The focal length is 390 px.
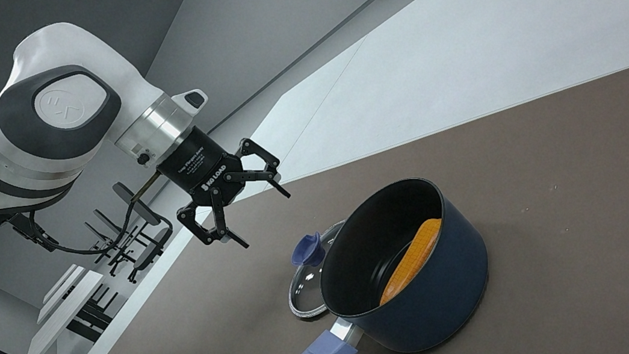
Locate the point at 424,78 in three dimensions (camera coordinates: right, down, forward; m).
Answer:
(0.237, -0.213, 0.828)

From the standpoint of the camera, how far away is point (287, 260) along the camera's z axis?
76.1cm

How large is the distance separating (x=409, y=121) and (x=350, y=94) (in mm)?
463

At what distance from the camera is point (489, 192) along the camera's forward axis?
450mm

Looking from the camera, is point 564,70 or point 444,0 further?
point 444,0

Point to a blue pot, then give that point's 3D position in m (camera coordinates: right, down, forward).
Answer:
[345,294], at (0.037, 0.137, 0.464)

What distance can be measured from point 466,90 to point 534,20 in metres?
0.160

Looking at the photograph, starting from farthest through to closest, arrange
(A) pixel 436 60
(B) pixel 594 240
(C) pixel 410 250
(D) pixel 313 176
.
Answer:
(D) pixel 313 176 > (A) pixel 436 60 > (C) pixel 410 250 > (B) pixel 594 240

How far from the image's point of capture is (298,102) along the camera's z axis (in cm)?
172.6

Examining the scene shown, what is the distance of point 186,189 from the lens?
0.518 meters

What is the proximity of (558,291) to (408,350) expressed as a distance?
0.493 feet

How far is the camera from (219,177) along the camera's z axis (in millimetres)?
537

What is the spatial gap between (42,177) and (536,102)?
22.50 inches

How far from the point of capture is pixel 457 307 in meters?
0.355

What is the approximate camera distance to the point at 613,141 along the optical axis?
1.191 ft

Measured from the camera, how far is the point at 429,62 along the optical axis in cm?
86.2

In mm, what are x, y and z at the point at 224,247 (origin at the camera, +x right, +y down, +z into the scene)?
(-247, 196, 1123)

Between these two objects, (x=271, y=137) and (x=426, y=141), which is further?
(x=271, y=137)
